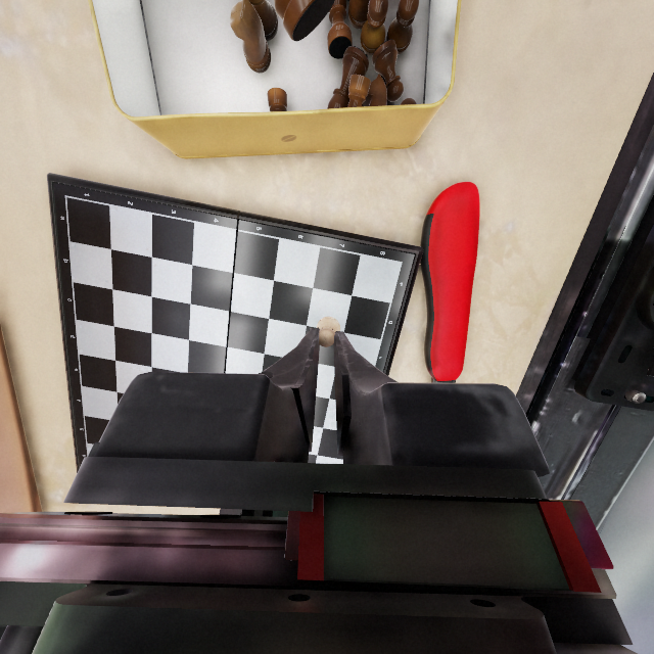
What distance is the red utility knife located at x=455, y=277 from the robot's fingertips? (in cm) Reply in plain English. Answer: Measured at the fingertips, my distance to the red utility knife located at x=455, y=277 is 11.9 centimeters.
left or right of the gripper, the brown chess knight located at x=259, y=53? Reply in plain English. Answer: From the hand's current position, the brown chess knight located at x=259, y=53 is to the left.
Identify whether the brown chess pawn located at x=388, y=53 is left or right of the gripper in the image. Reply in plain English. Answer: The brown chess pawn located at x=388, y=53 is positioned to the gripper's right.
Where along the depth axis is the brown chess pawn located at x=388, y=53, counting from the camera? (in cm) Reply in plain English. Answer: In this image, the depth of the brown chess pawn located at x=388, y=53 is roughly 15.4 centimeters.
